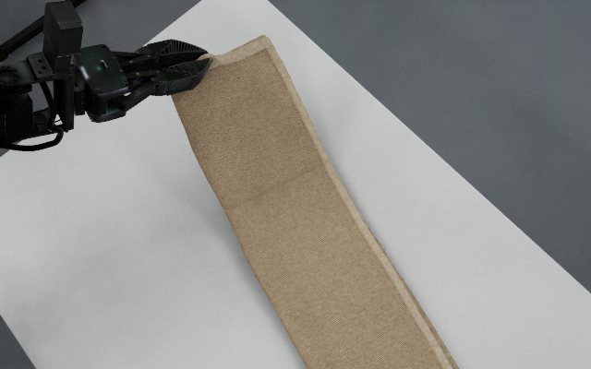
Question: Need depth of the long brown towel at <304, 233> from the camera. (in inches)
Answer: about 45.5 inches

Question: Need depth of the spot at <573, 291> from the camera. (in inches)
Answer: about 42.3 inches

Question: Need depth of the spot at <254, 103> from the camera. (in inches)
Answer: about 46.3 inches

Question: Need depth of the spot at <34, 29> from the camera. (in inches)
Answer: about 96.2 inches

